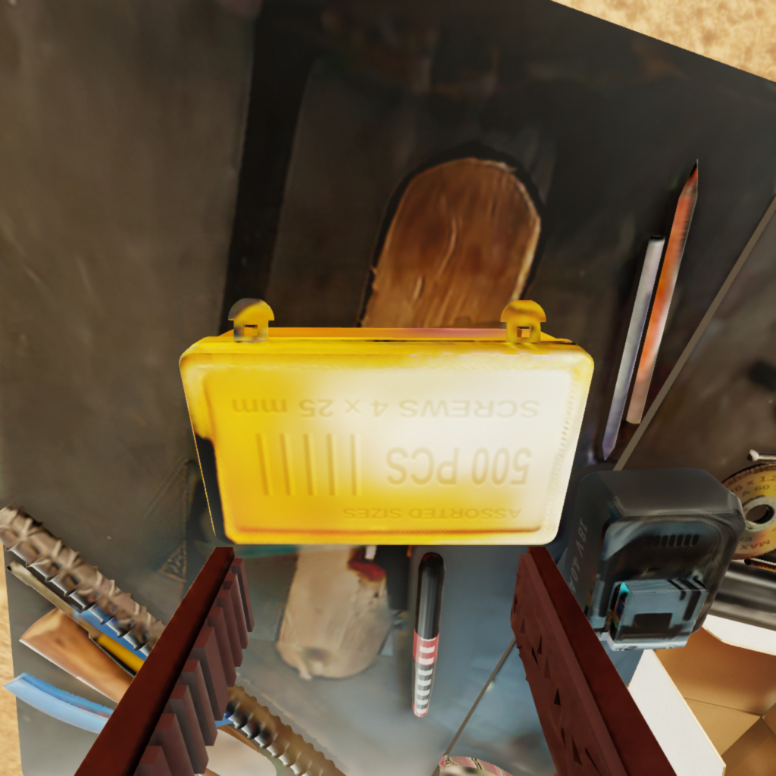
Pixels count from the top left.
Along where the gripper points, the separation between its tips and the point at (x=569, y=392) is 9 cm.
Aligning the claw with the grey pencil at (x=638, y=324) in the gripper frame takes 13 cm to the right and 3 cm up.
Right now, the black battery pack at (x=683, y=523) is 21 cm from the gripper tips.
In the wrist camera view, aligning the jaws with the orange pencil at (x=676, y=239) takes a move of 14 cm to the right and 7 cm up.
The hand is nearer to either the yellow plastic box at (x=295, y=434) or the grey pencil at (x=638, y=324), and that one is the yellow plastic box.
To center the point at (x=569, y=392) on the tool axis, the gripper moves 8 cm to the right and 1 cm up.
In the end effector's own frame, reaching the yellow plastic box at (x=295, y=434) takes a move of 4 cm to the left, 1 cm down and 9 cm forward.
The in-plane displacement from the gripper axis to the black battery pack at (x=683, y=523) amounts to 16 cm to the right and 7 cm down.
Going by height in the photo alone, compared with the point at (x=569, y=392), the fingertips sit lower.
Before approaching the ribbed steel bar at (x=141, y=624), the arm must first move 17 cm to the left and 18 cm down.
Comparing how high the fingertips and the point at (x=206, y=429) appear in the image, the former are lower.
